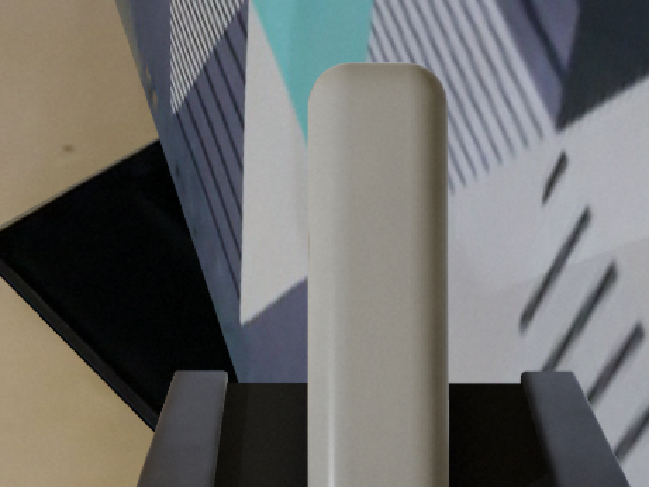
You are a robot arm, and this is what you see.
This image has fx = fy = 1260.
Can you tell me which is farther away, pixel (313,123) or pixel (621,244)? pixel (621,244)
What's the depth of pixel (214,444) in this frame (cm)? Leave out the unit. 9.6
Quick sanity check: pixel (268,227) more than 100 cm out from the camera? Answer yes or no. no
